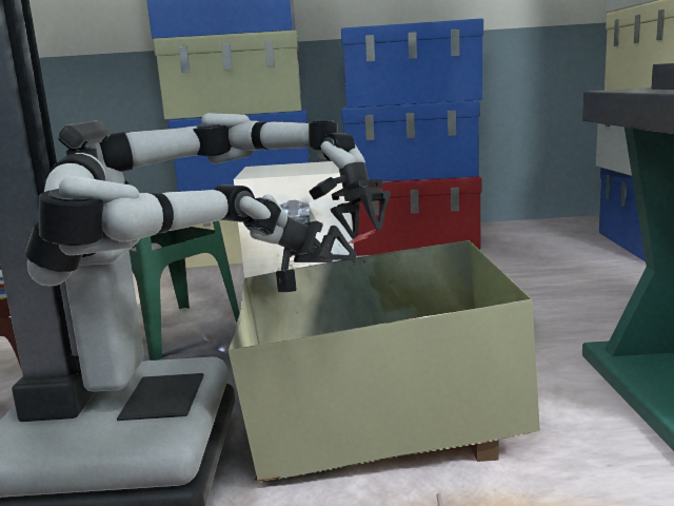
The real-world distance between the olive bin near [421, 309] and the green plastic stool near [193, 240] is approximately 0.86 m.
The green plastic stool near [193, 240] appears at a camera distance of 2.23 m.
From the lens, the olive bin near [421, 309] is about 1.86 m away.
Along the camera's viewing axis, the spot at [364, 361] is 1.36 m out.
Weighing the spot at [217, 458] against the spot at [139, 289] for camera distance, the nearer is the spot at [217, 458].
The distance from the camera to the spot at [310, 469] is 1.42 m.
